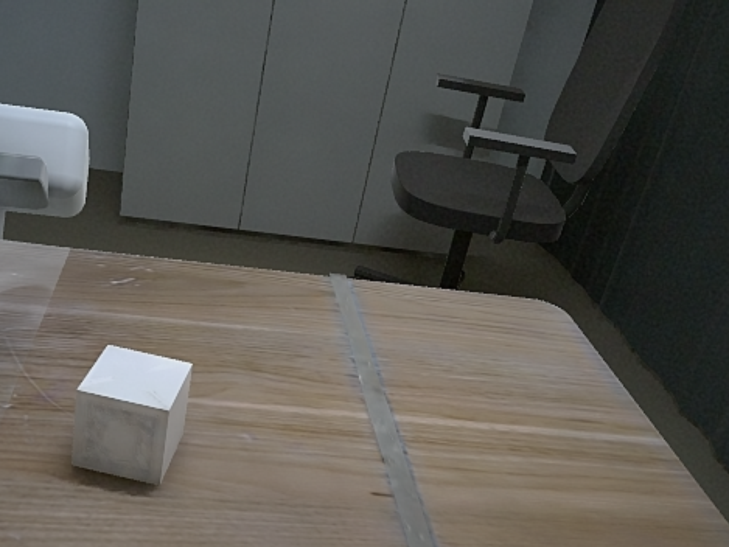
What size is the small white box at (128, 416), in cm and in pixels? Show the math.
Real size: about 7.4 cm
Edges: (115, 475), (143, 353)
Size in the image = sqrt((143 - 115)^2 + (475 - 353)^2) = 125 px
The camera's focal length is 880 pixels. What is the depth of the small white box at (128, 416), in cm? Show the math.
Distance from the camera = focal length * real size / size in the image = 880 * 7.4 / 125 = 52.1 cm
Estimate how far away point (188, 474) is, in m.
0.520
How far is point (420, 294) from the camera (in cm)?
80.0
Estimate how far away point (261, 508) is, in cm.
50.5
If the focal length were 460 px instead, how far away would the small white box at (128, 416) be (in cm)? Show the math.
Distance from the camera = focal length * real size / size in the image = 460 * 7.4 / 125 = 27.2 cm
